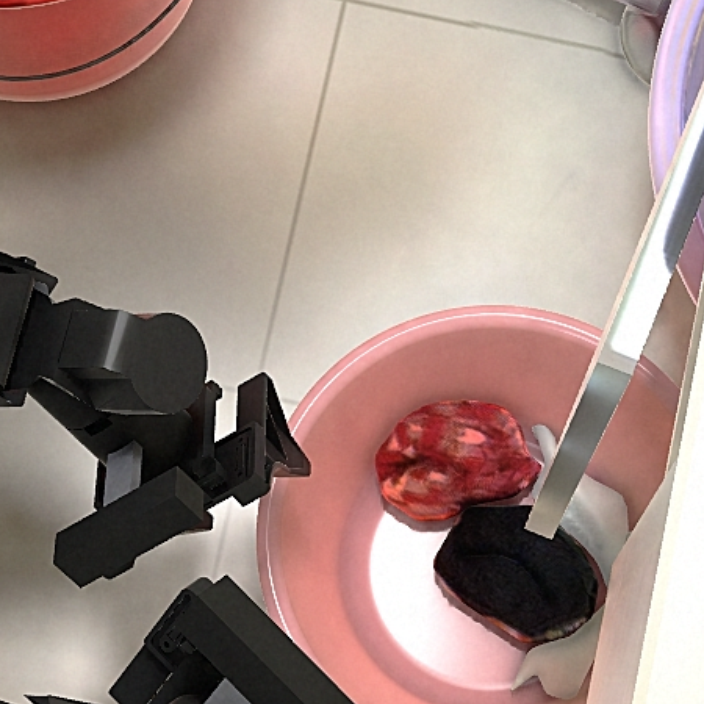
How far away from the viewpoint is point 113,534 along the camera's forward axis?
166.0cm

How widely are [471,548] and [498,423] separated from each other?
0.09 m

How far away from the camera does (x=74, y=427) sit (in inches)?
67.11

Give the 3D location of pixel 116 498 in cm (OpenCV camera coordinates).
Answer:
(-13.6, 8.4, 167.9)

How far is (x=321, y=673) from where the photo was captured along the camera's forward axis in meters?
1.40

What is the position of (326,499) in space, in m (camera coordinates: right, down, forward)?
(-0.017, 0.100, 1.967)

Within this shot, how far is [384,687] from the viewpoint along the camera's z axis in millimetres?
1945

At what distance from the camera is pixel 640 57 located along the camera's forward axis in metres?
2.08

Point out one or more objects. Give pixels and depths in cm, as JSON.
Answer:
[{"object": "black cloth", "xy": [498, 587], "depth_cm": 196.0}, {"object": "red mottled cloth", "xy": [462, 474], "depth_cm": 198.0}, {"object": "beige cloth", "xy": [559, 667], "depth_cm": 195.9}, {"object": "cabinet door", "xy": [545, 520], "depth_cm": 166.0}]

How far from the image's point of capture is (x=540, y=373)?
1.97m

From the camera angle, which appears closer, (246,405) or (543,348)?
(246,405)

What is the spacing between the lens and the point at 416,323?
193.2cm

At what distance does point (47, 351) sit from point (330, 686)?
345mm

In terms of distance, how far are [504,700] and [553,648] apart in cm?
5.1

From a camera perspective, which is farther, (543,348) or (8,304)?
(543,348)

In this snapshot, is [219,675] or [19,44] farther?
[19,44]

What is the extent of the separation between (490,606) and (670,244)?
673mm

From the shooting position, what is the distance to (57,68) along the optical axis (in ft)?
6.52
